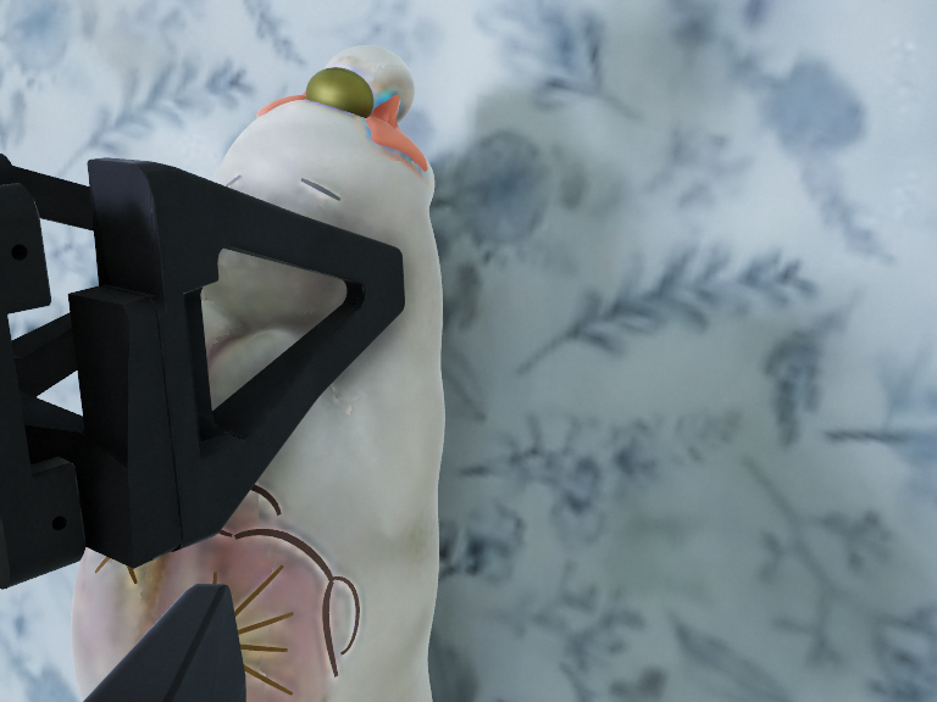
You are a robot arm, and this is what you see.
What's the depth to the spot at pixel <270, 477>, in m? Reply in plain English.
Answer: The spot at pixel <270, 477> is at a depth of 0.237 metres.
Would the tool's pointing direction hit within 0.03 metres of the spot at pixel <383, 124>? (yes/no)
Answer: no
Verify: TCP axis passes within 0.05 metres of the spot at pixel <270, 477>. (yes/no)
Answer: no
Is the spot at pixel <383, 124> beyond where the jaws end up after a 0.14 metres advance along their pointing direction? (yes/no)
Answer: yes
